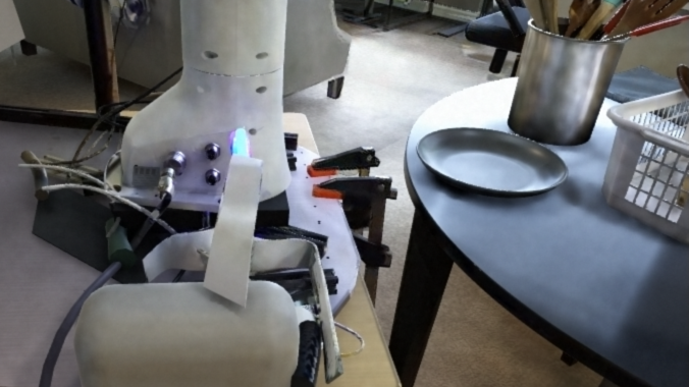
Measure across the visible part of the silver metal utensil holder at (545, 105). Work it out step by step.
Physical size ≈ 12.7 cm
Edges: (519, 72), (607, 90)
Apparent size = √((607 - 519)² + (90 - 72)²) = 90 px
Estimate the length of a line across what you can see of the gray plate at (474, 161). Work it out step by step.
Physical size ≈ 20.0 cm
Edges: (415, 148), (566, 178)
Apparent size = √((566 - 415)² + (178 - 148)²) = 154 px
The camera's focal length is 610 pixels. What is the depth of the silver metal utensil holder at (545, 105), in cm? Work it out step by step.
Distance from the camera = focal length · physical size / apparent size = 610 · 12.7 / 90 = 86.1 cm
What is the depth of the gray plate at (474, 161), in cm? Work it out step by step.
Distance from the camera = focal length · physical size / apparent size = 610 · 20.0 / 154 = 79.2 cm
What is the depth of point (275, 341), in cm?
45.1
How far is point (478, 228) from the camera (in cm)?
72.2
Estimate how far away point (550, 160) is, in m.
0.853
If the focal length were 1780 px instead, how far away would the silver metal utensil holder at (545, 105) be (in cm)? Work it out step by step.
Distance from the camera = focal length · physical size / apparent size = 1780 · 12.7 / 90 = 251.2 cm
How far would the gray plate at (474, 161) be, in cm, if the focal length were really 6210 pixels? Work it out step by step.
Distance from the camera = focal length · physical size / apparent size = 6210 · 20.0 / 154 = 806.5 cm
